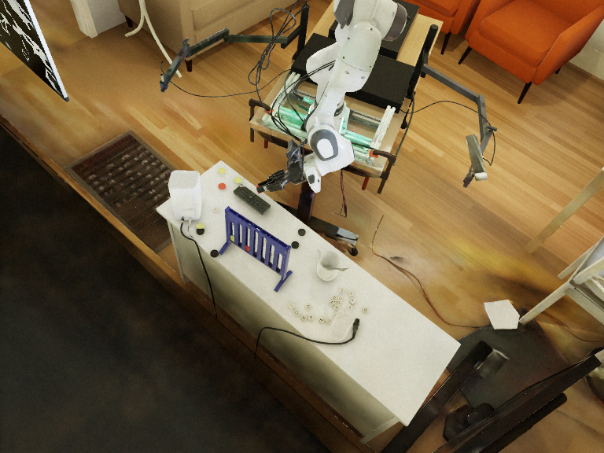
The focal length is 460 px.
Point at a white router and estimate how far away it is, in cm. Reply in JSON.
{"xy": [183, 190], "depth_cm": 162.8}
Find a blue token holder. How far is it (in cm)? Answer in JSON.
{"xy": [273, 241], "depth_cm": 150.5}
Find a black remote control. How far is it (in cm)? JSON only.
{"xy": [259, 201], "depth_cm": 184.9}
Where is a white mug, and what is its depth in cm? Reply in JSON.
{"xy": [333, 259], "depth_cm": 170.9}
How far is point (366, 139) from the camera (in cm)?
193.6
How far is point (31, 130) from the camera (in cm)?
276.5
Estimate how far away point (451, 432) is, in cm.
202.6
